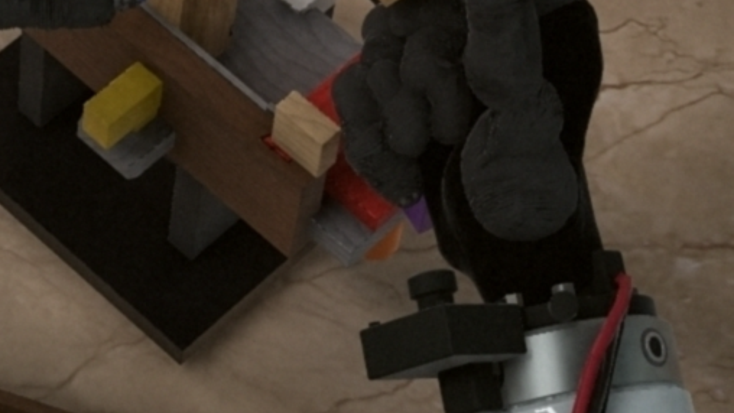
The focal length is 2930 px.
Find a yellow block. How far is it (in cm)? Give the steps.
Pixel: (139, 103)
Edges: (89, 135), (158, 78)
Size in pixels = √((158 − 89)² + (135 − 78)²) = 89 px
Actual size ≈ 3.4 cm
Distance from the camera = focal length × actual size / size in pixels = 2930 × 3.4 / 89 = 111.9 cm
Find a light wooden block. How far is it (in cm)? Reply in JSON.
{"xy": [302, 127], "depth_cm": 106.6}
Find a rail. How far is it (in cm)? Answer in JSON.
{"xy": [227, 133], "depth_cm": 109.7}
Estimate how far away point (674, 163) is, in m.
1.315
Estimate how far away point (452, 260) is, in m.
1.012
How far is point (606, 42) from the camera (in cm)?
135.1
